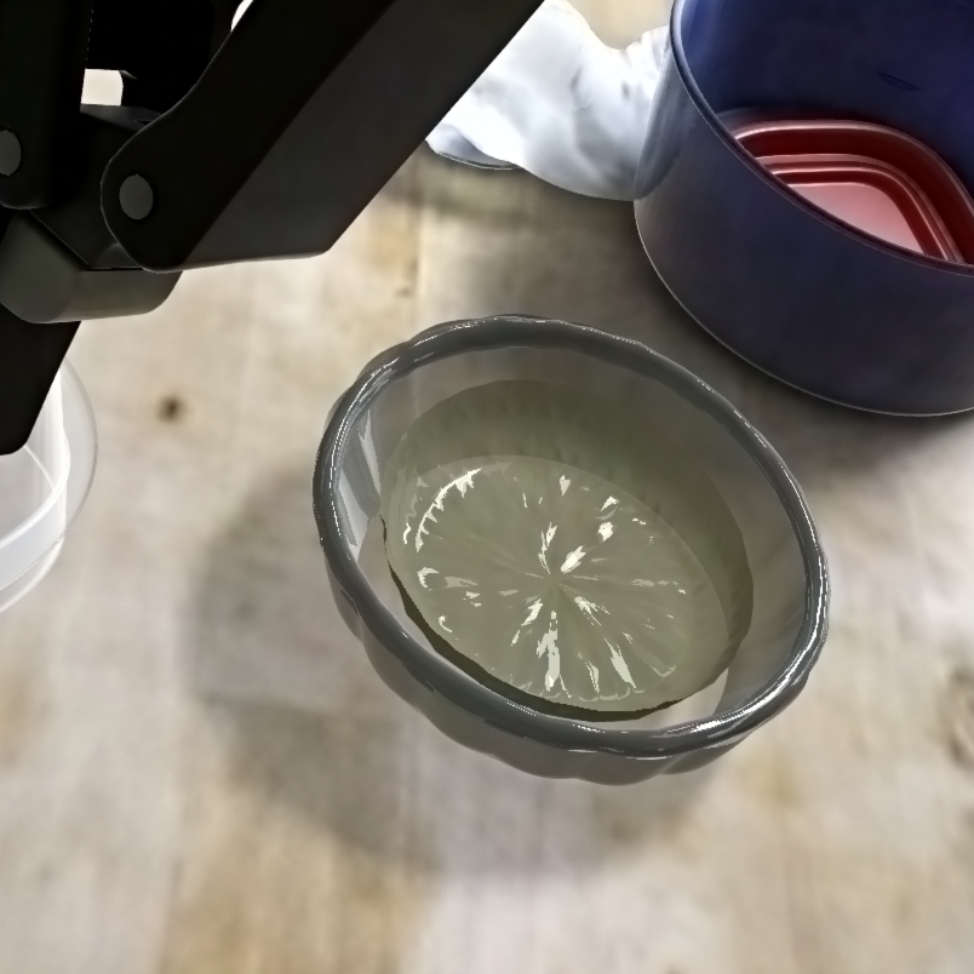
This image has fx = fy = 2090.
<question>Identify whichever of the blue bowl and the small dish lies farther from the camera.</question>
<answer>The blue bowl</answer>
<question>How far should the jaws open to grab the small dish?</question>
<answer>9.4 centimeters</answer>
